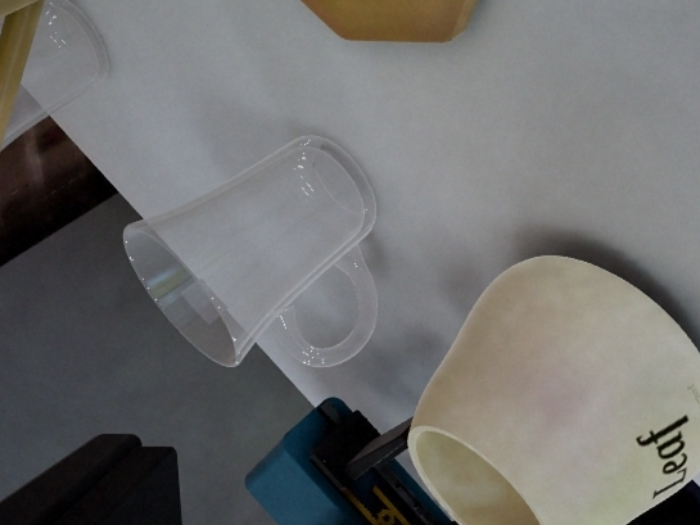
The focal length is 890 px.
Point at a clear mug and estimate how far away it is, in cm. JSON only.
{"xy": [297, 204], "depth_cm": 41.3}
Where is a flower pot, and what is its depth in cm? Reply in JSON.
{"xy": [552, 393], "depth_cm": 30.9}
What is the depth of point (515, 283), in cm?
34.5
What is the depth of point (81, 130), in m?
0.705
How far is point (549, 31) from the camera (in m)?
0.302
